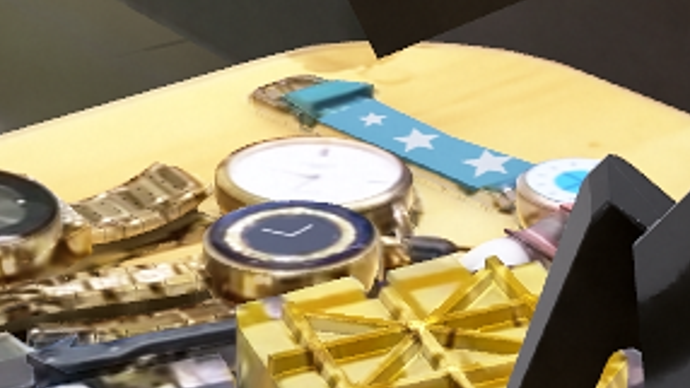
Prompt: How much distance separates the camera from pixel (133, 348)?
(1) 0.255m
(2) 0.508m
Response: 2

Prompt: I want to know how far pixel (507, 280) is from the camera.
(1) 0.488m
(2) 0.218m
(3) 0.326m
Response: 1

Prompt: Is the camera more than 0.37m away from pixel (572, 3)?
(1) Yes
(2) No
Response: 1

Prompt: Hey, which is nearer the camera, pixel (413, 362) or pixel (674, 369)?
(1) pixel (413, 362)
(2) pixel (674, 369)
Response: 2

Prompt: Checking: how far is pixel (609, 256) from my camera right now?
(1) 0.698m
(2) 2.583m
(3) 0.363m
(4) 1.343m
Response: 3

